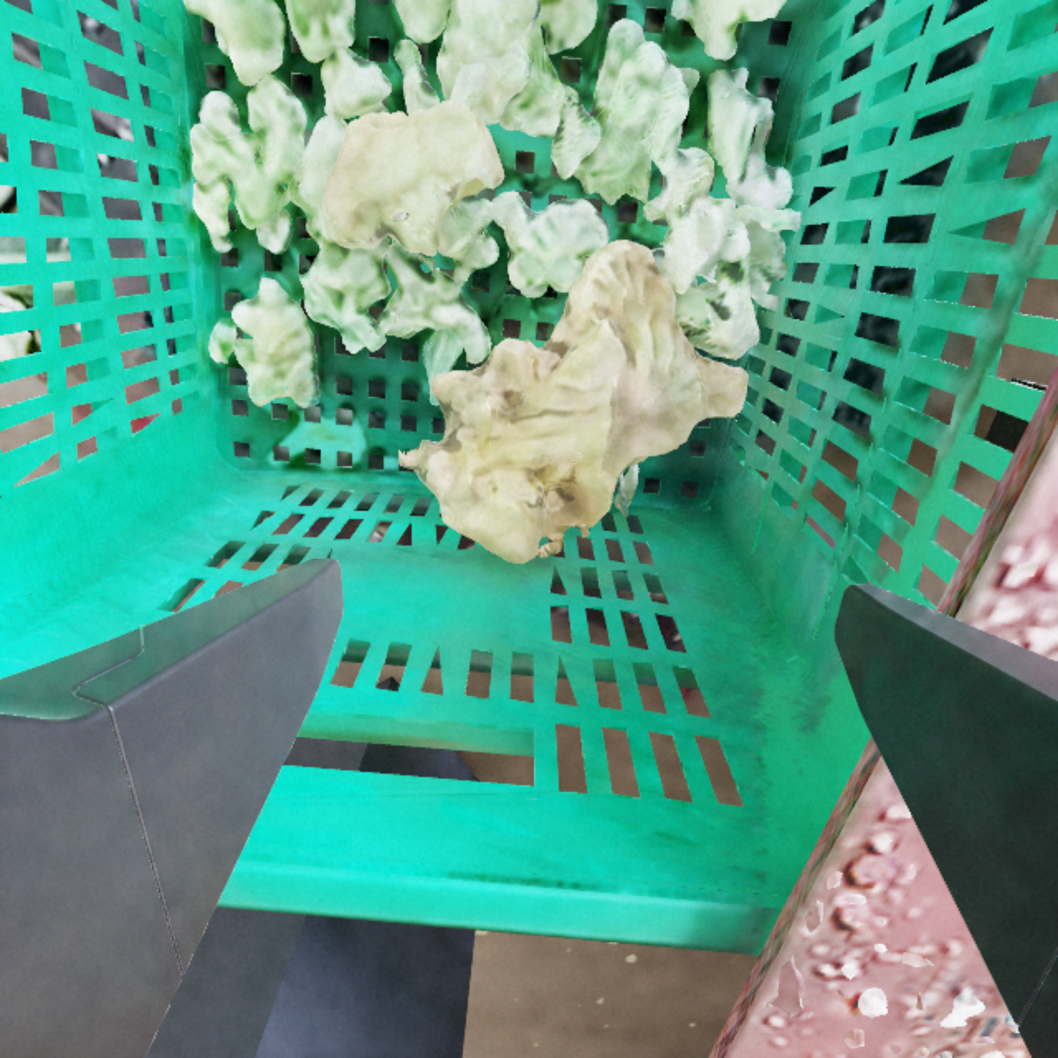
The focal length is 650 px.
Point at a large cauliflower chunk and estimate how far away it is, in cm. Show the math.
Position in the image: (498, 483)
Endpoints: (441, 511), (679, 322)
Apparent span = sqrt((679 - 441)^2 + (511 - 322)^2) = 304 px
Real span ≈ 15.8 cm
Depth = focal length * real span / apparent span = 650 * 15.8 / 304 = 33.8 cm
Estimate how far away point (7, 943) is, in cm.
5.1
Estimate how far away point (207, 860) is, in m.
0.08
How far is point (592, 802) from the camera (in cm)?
19.7
